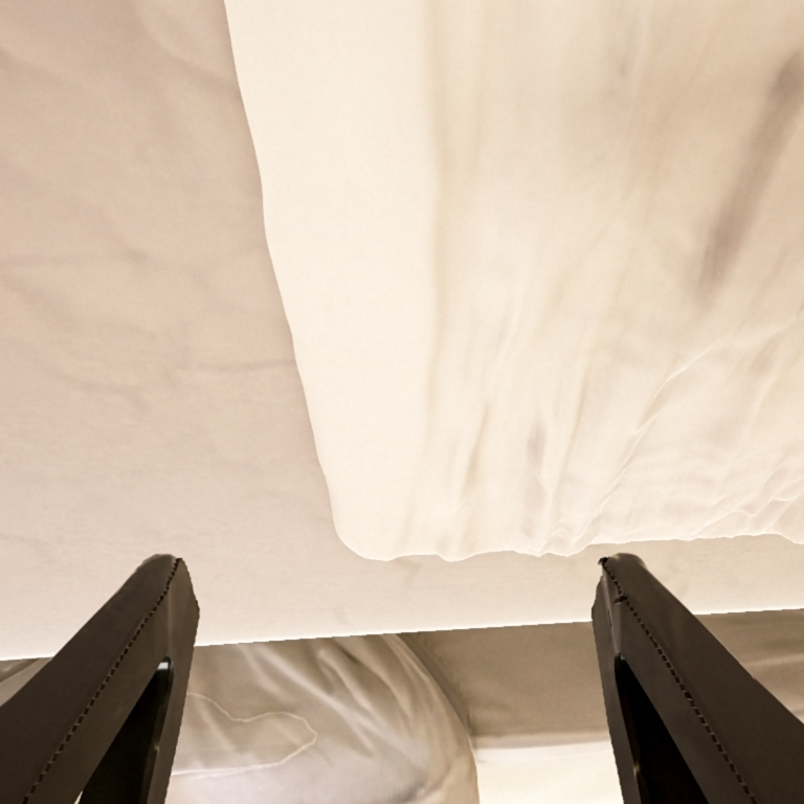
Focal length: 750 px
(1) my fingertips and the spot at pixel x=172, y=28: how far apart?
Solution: 18.4 cm
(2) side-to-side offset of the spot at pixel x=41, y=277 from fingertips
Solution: 13.9 cm left
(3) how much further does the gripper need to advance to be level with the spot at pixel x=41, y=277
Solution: 18.8 cm
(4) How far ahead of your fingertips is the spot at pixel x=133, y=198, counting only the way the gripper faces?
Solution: 18.1 cm
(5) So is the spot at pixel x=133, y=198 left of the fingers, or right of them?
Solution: Left
